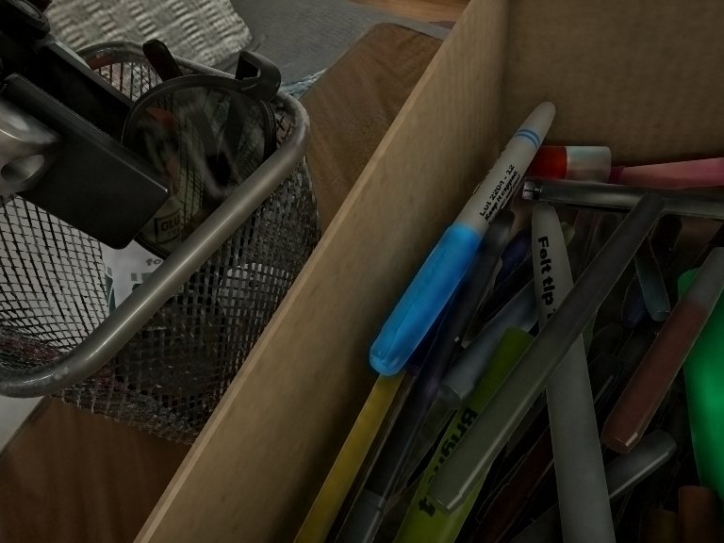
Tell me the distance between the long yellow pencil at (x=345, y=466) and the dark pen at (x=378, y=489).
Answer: 0.012 meters.
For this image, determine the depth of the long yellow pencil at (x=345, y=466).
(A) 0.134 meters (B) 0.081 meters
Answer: A
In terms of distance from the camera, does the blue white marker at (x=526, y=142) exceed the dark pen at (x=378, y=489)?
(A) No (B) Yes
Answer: B
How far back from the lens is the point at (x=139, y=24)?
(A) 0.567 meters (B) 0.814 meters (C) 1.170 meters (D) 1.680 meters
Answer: C
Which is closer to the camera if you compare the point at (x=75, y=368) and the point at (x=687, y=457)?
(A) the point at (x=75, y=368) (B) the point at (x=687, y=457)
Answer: A
